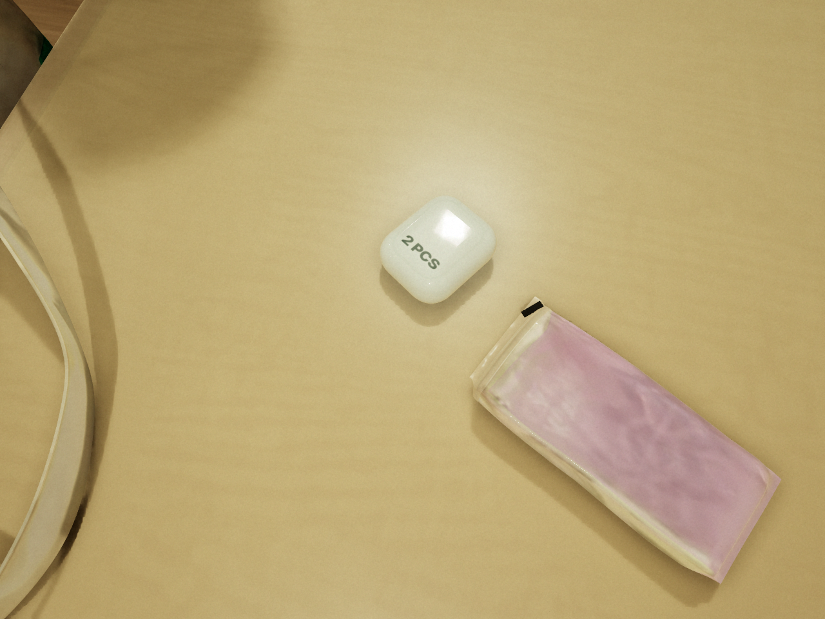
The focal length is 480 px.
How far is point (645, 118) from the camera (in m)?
0.282
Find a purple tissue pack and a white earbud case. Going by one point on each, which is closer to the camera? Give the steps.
Purple tissue pack: at (587, 436), depth ~ 19.3 cm
White earbud case: at (436, 245), depth ~ 22.9 cm
Comparison: 19.3 < 22.9
Closer to the camera: purple tissue pack
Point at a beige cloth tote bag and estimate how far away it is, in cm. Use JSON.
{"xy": [27, 547], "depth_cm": 18.0}
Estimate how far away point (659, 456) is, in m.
0.190
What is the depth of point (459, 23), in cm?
31.6
